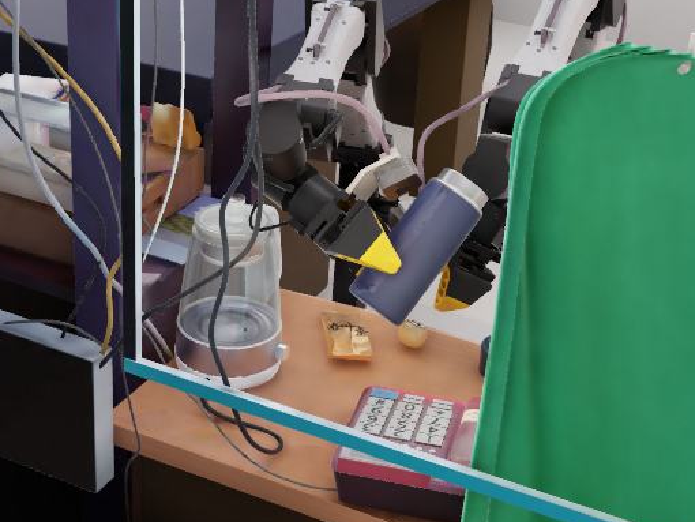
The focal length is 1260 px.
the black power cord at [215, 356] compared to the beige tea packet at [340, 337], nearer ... The black power cord
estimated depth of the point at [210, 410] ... 1.39 metres
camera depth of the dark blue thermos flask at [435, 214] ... 1.27 metres
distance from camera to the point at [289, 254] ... 2.39 metres
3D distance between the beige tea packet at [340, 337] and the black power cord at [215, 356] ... 0.32 metres
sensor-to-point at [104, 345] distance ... 1.31 metres
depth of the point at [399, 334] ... 1.56 metres
